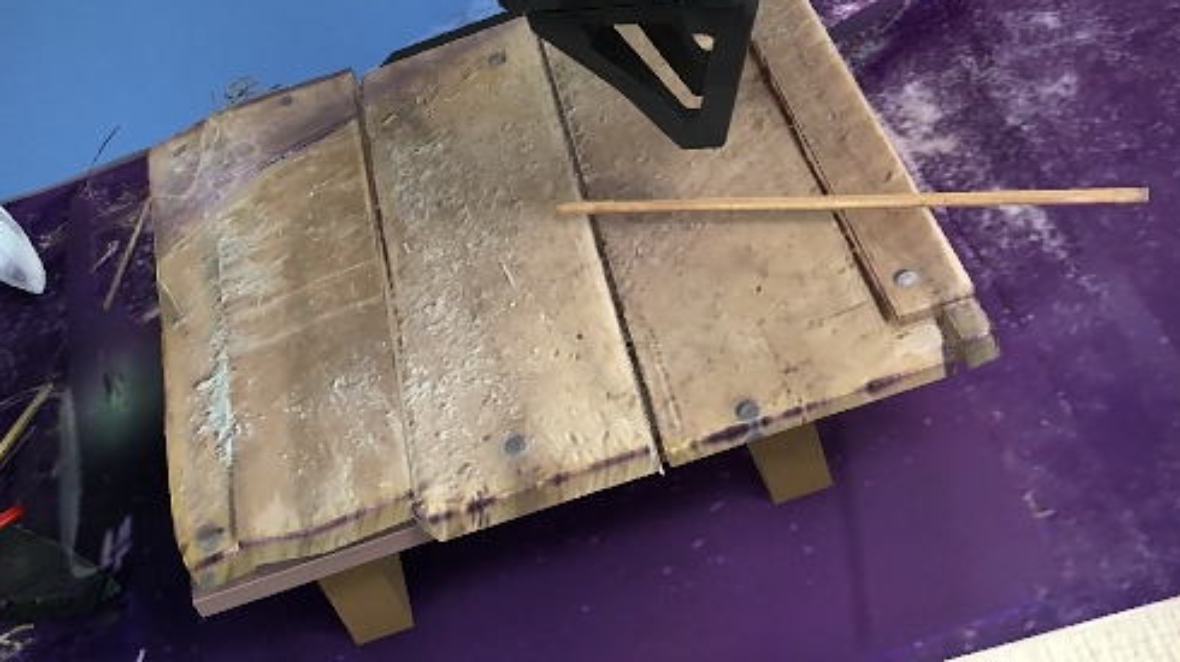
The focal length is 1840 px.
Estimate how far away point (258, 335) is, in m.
0.614
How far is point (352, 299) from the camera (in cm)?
61.4
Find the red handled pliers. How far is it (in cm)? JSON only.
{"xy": [15, 588], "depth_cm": 65.1}
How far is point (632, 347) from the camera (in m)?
0.582
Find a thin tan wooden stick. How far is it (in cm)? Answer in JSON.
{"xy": [1055, 198], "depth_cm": 56.0}
